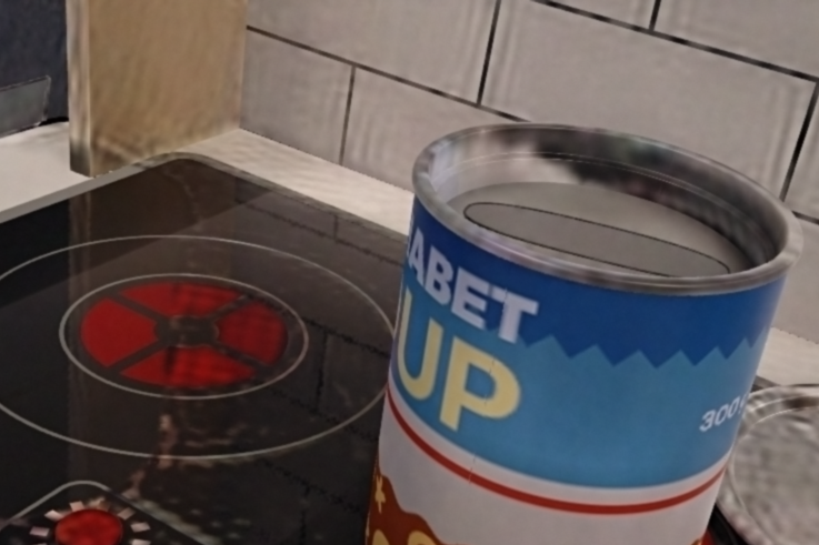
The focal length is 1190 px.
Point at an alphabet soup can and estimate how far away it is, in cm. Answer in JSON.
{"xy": [551, 282], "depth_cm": 17.6}
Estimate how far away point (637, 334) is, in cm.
17.7
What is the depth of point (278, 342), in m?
0.299
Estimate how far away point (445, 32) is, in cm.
37.5
